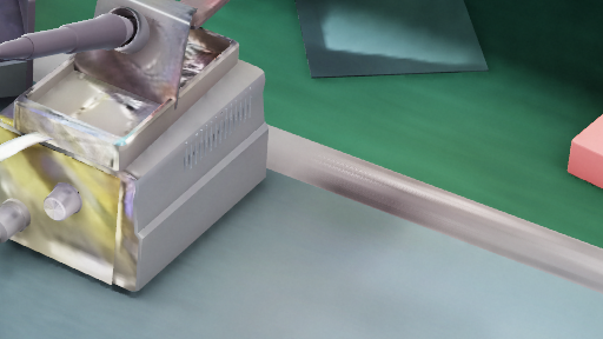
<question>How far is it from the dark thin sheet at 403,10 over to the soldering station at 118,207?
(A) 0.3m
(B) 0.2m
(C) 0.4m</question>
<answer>C</answer>
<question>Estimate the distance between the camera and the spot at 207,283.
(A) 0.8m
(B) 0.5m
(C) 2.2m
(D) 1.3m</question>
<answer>C</answer>
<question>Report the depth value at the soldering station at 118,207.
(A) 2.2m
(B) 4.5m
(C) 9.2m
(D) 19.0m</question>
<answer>A</answer>
